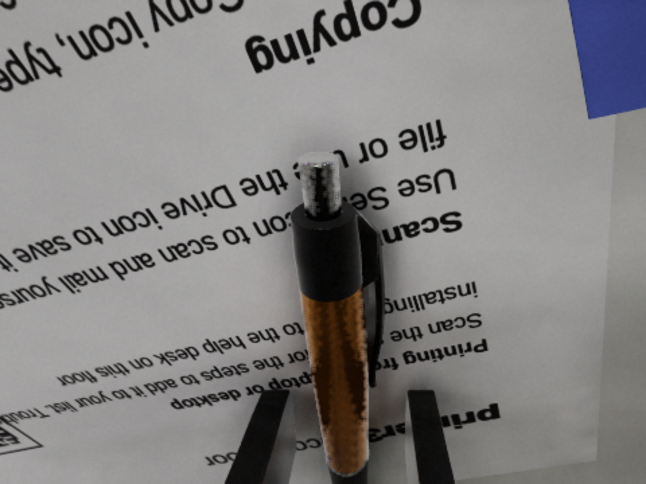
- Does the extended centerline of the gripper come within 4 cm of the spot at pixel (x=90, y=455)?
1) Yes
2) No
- 2
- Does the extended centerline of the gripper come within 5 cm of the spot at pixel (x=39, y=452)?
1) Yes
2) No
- 2
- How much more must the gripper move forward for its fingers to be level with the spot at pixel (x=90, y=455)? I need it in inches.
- 0.3 in
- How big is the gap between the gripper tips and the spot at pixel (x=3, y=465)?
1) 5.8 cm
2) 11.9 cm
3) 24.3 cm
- 2
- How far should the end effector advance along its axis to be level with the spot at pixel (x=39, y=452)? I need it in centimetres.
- 0.7 cm
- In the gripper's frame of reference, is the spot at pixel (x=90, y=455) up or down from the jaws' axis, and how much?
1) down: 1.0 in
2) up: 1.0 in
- 1
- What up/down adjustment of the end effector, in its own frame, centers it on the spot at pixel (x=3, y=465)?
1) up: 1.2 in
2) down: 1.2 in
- 2
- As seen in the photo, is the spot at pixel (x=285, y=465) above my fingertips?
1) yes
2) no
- 2
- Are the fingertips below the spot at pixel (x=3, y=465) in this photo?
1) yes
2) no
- 2
